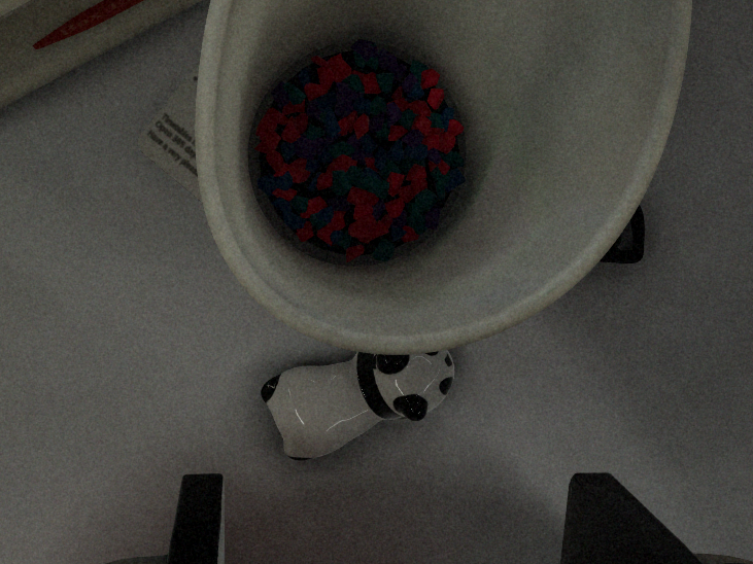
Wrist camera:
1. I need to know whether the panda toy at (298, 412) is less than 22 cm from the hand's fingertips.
Yes.
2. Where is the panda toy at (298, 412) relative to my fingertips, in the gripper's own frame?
Using the gripper's own axes, the move from the fingertips to the panda toy at (298, 412) is 1.1 cm to the left, 1.2 cm down and 8.7 cm forward.
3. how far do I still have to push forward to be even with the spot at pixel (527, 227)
Counting only the direction the gripper points, the spot at pixel (527, 227) is ahead of the jaw tips by 3.0 cm.
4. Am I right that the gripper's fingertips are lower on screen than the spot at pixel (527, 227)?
Yes.
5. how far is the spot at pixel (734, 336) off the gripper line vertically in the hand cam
The up/down move of the end effector in its own frame that lines it up with the spot at pixel (734, 336) is 0.5 cm up.
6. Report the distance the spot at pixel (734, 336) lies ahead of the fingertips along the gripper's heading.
The forward distance from the fingertips along the gripper's pointing direction to the spot at pixel (734, 336) is 10.5 cm.
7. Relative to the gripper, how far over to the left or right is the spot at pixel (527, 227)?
Seen from the wrist camera, the spot at pixel (527, 227) is offset from the fingertips by 3.1 cm to the right.
